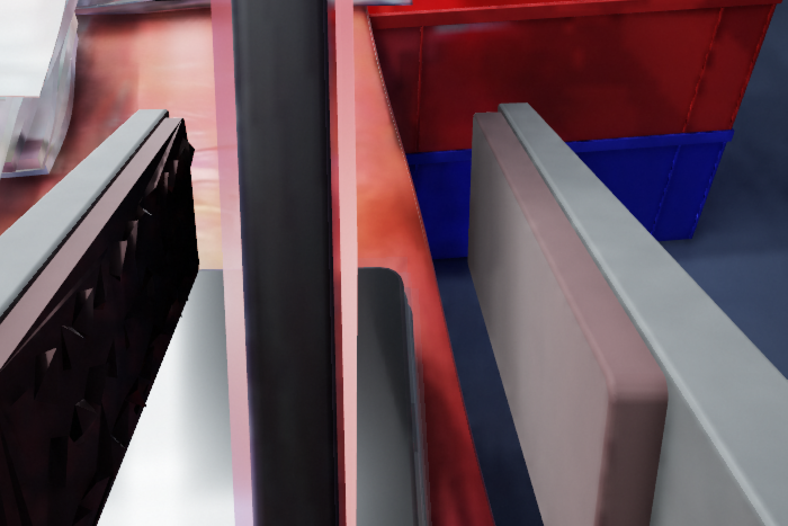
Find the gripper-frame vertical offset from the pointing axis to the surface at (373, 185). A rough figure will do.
down: 5 in

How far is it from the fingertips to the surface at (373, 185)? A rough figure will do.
15 in

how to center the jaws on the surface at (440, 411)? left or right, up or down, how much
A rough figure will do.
right: 2 in; down: 7 in

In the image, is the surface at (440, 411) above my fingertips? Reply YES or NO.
NO

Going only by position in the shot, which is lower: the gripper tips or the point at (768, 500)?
the point at (768, 500)

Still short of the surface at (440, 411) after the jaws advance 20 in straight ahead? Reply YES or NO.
NO

